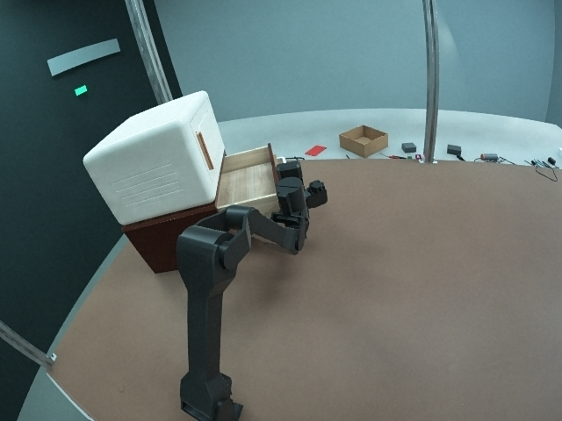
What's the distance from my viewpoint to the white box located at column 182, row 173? 22 inches
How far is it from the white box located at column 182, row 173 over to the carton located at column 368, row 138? 39 inches
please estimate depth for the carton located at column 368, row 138 48 inches
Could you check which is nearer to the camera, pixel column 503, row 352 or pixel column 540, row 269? pixel column 503, row 352
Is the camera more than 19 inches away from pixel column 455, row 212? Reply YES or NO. YES
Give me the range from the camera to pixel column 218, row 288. 12 inches
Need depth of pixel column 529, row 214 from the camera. 23 inches
